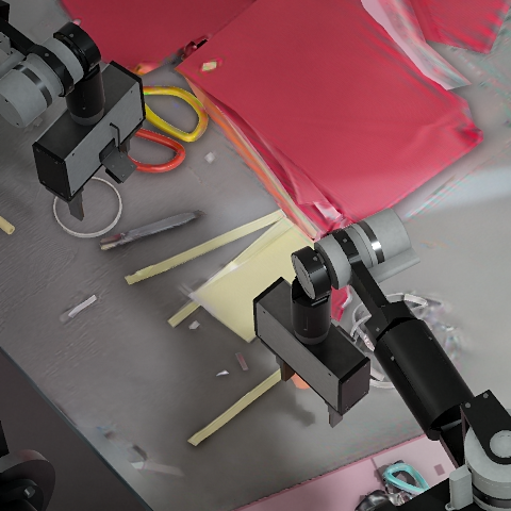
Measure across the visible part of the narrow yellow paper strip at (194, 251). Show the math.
Physical size ~ 20.9 cm
Edges: (127, 281), (284, 213)
Size in pixels = sqrt((284 - 127)**2 + (281 - 213)**2) = 171 px
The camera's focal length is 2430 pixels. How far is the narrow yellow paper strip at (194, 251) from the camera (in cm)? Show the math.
Depth = focal length * physical size / size in pixels = 2430 * 20.9 / 171 = 297.0 cm
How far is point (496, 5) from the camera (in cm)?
312.7
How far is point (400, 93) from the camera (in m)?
3.05
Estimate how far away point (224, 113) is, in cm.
303.6
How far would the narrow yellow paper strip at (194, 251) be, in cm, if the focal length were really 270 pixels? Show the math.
Depth = focal length * physical size / size in pixels = 270 * 20.9 / 171 = 33.0 cm
